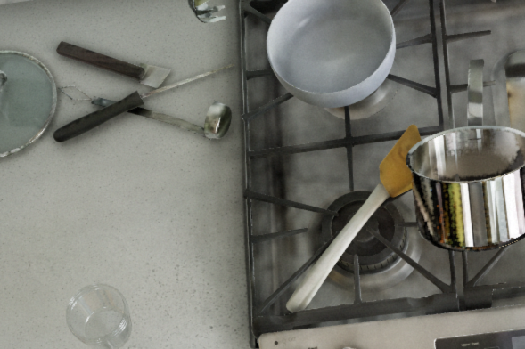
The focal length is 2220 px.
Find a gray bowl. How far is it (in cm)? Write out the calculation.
Location: (339, 46)
Opposite edges: (267, 53), (394, 53)
Span in the image = 394 - 267 = 127 px
True span ≈ 18.0 cm
Depth = focal length × true span / span in the image = 2220 × 18.0 / 127 = 314.6 cm
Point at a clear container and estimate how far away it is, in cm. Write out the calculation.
Location: (91, 308)
Opposite edges: (81, 289), (120, 348)
Span in the image = √((120 - 81)² + (348 - 289)²) = 71 px
True span ≈ 9.4 cm
Depth = focal length × true span / span in the image = 2220 × 9.4 / 71 = 293.9 cm
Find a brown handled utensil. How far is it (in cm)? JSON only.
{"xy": [106, 62], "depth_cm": 317.0}
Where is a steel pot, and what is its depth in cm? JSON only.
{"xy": [462, 206], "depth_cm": 280.8}
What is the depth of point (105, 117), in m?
3.127
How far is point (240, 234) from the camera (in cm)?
302.9
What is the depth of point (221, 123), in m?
3.062
